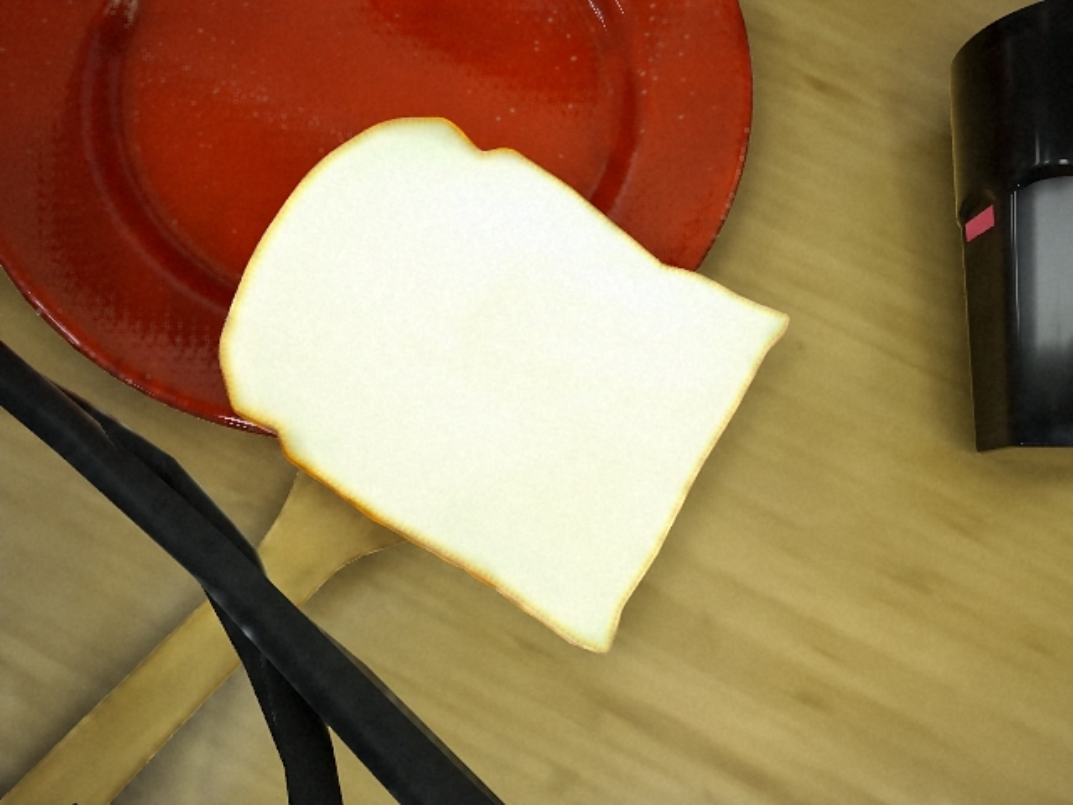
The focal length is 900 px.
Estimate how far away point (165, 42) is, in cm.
31.3
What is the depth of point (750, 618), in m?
0.276
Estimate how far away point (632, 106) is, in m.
0.308
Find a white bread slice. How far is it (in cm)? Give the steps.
Pixel: (488, 282)
Opposite edges: (266, 230), (691, 486)
Apparent span = √((691 - 266)² + (486 - 230)²) = 496 px
True span ≈ 13.1 cm
Depth = focal length · true span / apparent span = 900 · 13.1 / 496 = 23.8 cm
